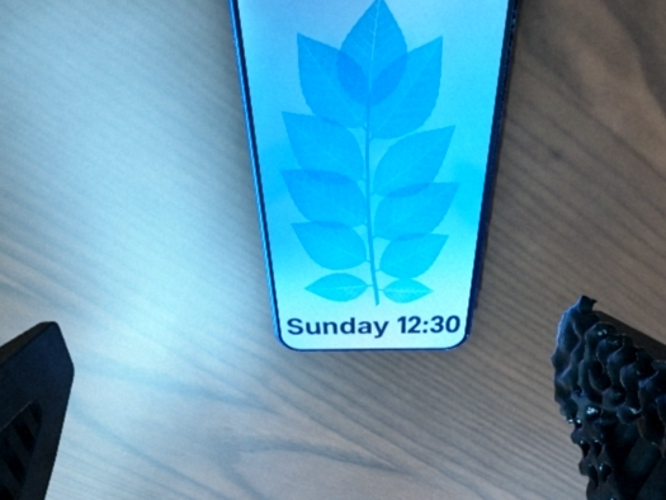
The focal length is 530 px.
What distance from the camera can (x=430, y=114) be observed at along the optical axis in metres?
0.156

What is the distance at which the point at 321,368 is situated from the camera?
9.06 inches

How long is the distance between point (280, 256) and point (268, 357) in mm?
60

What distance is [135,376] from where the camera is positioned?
0.232 meters

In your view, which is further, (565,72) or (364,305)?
(364,305)

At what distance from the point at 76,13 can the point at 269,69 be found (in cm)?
5.8

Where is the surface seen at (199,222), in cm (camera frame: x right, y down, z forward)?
(-4.8, -1.0, 18.7)

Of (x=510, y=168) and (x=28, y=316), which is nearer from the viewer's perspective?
(x=510, y=168)

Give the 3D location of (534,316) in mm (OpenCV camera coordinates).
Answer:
(80, 27, 215)

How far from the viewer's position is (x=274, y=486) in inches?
11.07

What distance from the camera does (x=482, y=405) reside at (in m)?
0.245

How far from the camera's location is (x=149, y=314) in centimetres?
21.1

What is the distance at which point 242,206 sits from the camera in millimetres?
183

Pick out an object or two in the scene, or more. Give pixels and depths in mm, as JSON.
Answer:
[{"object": "phone", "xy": [365, 216], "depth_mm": 176}]

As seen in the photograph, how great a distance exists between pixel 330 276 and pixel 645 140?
0.111 metres

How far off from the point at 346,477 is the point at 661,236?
0.608ft

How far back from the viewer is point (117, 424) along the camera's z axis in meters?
0.251

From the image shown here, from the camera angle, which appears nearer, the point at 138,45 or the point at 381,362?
the point at 138,45
